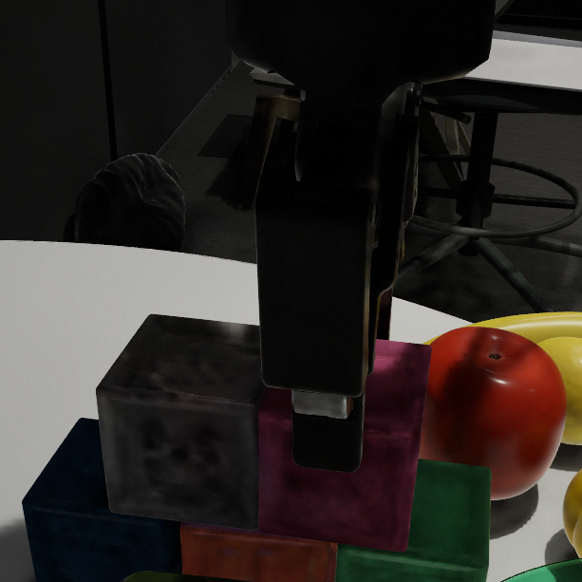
- depth separation pixel (x=572, y=532) to the chair at pixel (x=486, y=99): 1.41 m.
- depth separation pixel (x=328, y=119) to pixel (x=229, y=514): 0.09 m.
- depth separation pixel (x=467, y=368) to pixel (x=46, y=151): 1.71 m.
- depth separation pixel (x=357, y=283) to pixel (x=513, y=542): 0.17 m.
- pixel (x=229, y=514) → the chair at pixel (x=486, y=99) length: 1.58 m.
